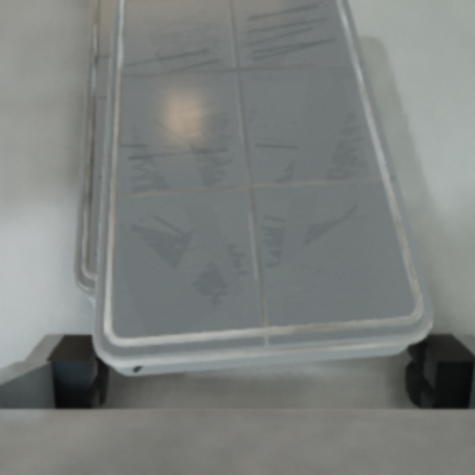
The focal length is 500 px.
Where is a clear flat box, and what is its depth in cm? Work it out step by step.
Location: (200, 178)
Edge pixels: (102, 188), (400, 188)
Size in the image = 400 - 102 = 298 px
Real size ≈ 7.5 cm
Distance = focal length · real size / size in the image = 500 · 7.5 / 298 = 12.6 cm
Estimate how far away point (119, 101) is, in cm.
14.1
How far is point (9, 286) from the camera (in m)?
0.157
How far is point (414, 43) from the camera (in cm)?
21.0
